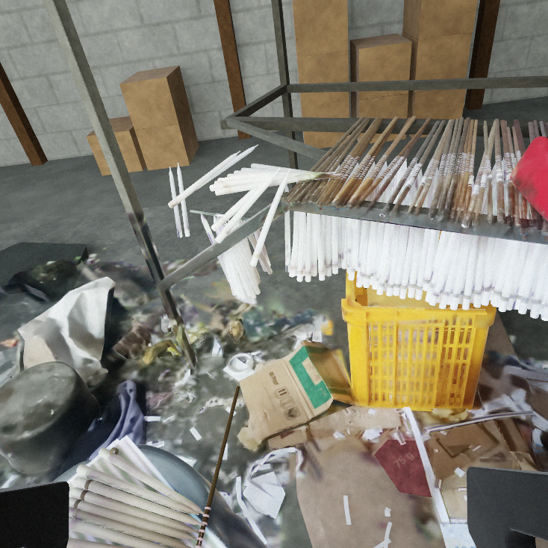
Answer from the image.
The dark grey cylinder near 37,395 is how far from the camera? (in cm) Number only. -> 106.4
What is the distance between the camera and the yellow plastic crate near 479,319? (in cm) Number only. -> 84.6
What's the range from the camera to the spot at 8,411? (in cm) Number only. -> 103.2
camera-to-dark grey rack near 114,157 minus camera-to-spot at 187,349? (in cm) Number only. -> -35.8
